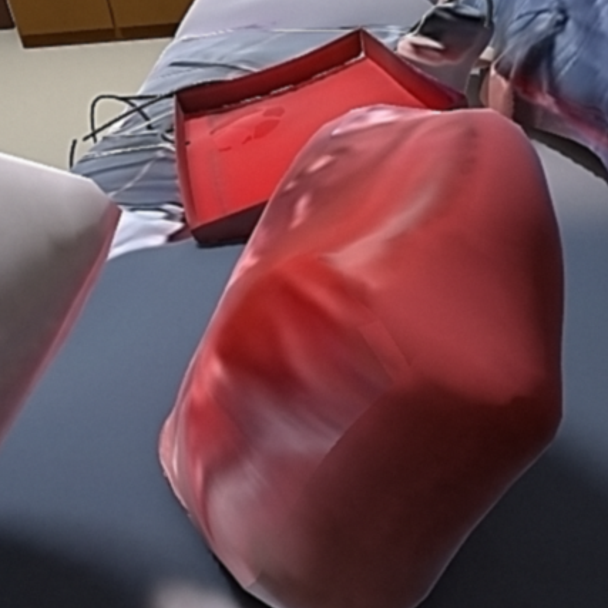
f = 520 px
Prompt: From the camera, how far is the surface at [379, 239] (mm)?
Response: 143 mm

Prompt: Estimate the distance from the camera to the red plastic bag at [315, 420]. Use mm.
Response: 151 mm

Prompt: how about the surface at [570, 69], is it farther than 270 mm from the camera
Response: Yep

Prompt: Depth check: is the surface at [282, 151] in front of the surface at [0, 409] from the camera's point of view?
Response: Nope

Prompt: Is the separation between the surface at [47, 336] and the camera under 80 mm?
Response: Nope

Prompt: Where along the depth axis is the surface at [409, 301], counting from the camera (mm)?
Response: 136 mm

